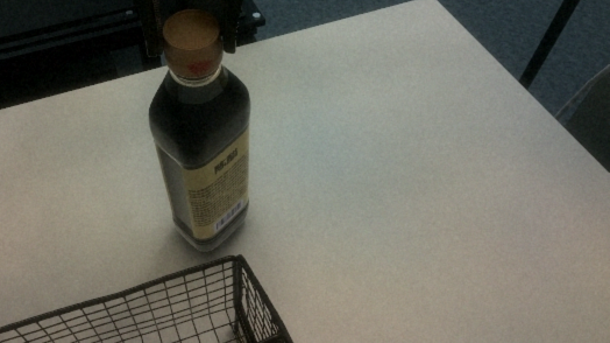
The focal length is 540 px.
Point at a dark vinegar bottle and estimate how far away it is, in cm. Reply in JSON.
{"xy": [193, 138], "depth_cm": 32.9}
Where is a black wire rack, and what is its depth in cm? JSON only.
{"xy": [248, 330], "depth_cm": 39.1}
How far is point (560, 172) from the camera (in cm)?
53.4
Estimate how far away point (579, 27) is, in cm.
183.9
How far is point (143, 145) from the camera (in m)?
0.56
